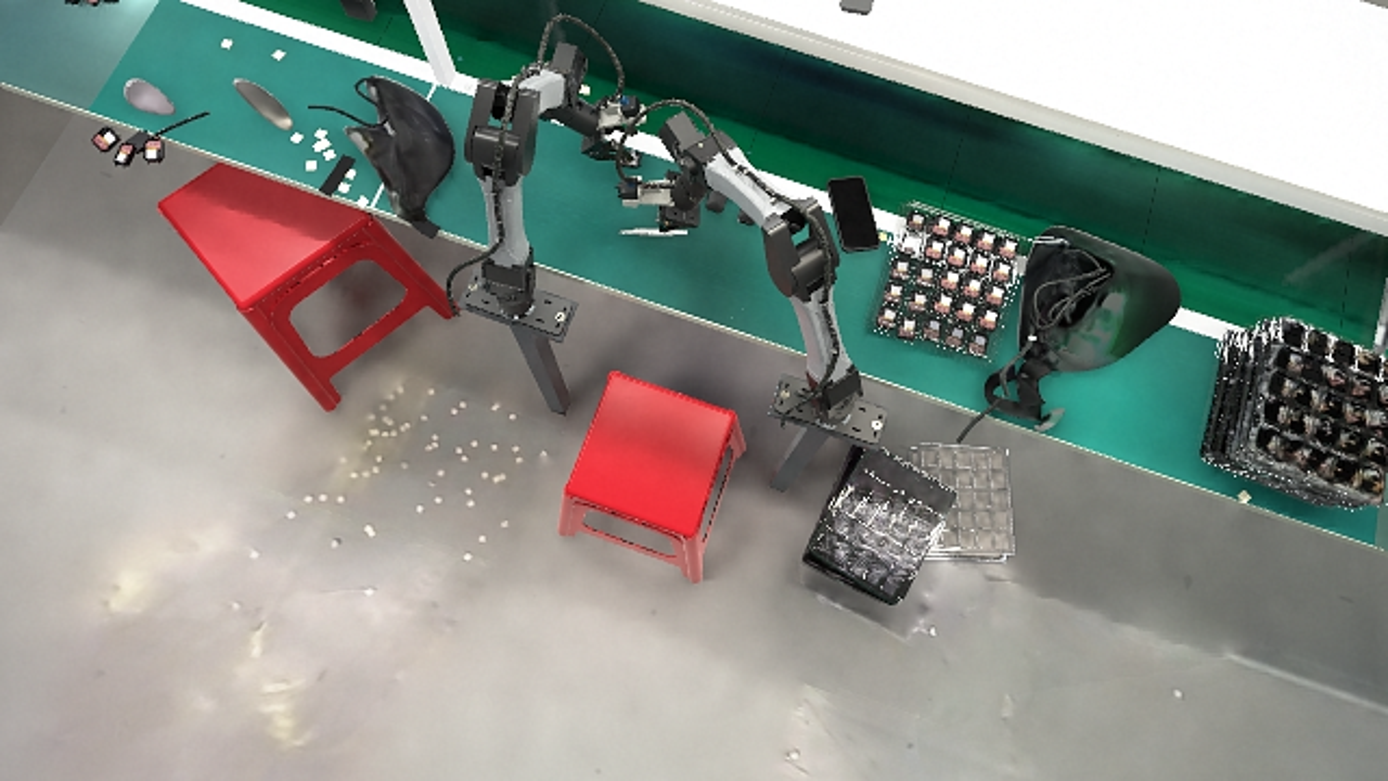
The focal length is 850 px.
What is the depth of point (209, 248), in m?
1.821
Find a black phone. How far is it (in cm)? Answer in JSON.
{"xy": [857, 205], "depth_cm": 169.8}
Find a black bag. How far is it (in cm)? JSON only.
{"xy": [1065, 270], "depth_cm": 163.4}
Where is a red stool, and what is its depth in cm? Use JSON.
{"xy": [630, 467], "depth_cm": 180.8}
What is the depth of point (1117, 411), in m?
1.603
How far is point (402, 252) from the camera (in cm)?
201.1
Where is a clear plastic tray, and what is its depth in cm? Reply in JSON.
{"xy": [905, 289], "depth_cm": 163.8}
